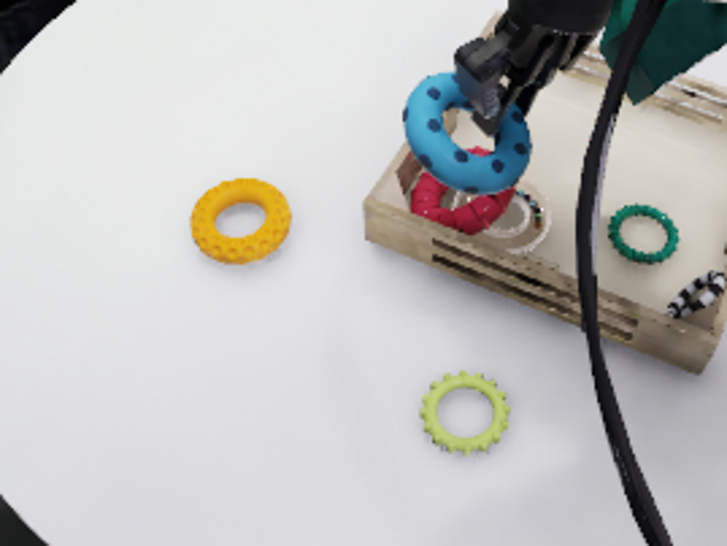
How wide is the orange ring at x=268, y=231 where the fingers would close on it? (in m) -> 0.087
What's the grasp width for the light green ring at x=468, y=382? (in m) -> 0.062
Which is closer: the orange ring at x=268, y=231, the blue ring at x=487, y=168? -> blue ring
